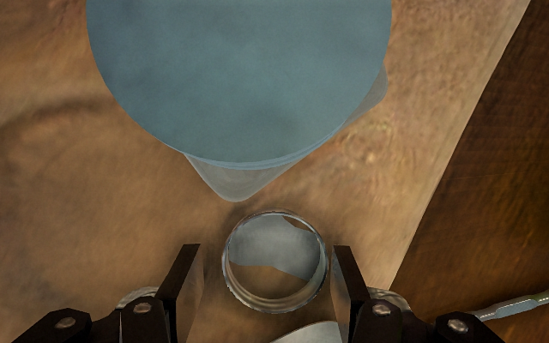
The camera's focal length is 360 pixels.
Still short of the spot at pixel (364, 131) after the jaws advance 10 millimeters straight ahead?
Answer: yep
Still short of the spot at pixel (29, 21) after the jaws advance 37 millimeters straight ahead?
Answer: nope
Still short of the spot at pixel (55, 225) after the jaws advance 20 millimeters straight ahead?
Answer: nope
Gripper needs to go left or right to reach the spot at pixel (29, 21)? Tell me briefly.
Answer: Easy: left.
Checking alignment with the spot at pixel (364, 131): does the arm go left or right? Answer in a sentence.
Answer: That's right.
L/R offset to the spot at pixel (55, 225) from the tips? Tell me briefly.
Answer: For the spot at pixel (55, 225): 90 millimeters left.
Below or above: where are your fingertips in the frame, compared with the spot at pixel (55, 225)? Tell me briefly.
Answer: In the frame, the fingertips are below the spot at pixel (55, 225).
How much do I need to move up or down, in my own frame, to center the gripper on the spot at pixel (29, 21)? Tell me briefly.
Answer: 95 millimeters up.
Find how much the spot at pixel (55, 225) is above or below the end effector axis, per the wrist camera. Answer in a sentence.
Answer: Move 13 millimeters up.
